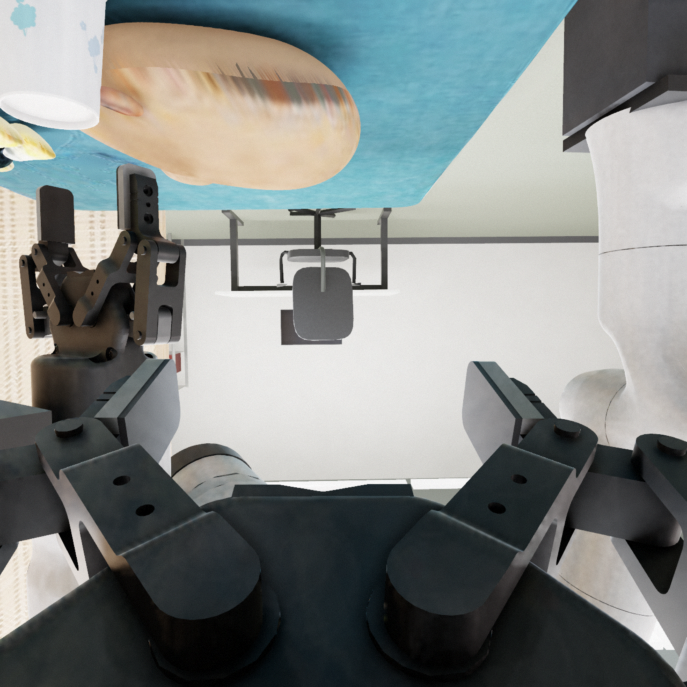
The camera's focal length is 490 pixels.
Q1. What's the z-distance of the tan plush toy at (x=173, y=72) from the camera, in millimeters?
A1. Around 321 millimeters.

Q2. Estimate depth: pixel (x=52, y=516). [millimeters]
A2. 95 millimeters, roughly.

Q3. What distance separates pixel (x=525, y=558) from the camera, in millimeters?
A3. Roughly 64 millimeters.

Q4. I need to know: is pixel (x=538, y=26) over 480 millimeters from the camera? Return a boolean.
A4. False

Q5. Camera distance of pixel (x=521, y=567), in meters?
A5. About 0.064 meters.

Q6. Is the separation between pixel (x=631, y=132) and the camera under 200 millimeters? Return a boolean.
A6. False

